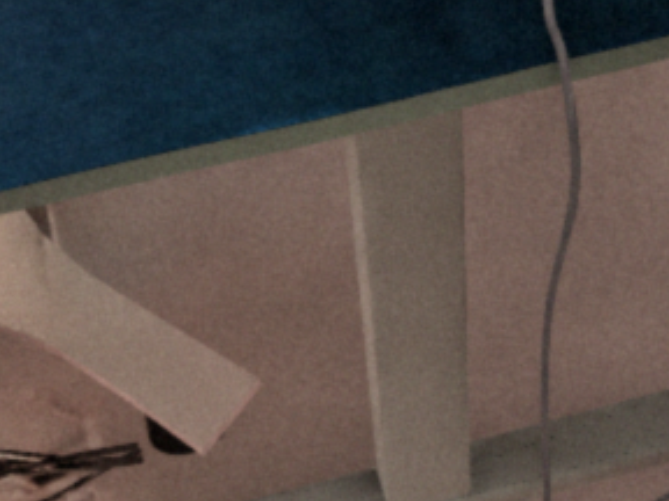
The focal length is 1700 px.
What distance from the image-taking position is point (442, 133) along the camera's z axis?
1.223m

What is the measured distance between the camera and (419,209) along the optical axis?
50.51 inches

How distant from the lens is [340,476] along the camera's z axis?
1655mm

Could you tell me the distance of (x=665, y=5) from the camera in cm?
103.0

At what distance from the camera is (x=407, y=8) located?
1045 mm

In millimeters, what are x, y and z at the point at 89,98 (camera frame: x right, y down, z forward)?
(-147, -91, 1016)

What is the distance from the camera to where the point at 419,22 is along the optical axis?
1.037 m

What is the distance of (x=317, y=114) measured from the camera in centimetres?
99.4

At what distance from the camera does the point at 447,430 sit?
1531 millimetres

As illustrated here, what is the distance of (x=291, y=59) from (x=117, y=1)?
4.99 inches

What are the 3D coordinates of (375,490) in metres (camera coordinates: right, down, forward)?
(0.039, 0.231, 1.640)

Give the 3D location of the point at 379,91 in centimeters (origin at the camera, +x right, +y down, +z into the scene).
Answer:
(2.7, -9.4, 100.2)

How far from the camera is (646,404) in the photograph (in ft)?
5.505
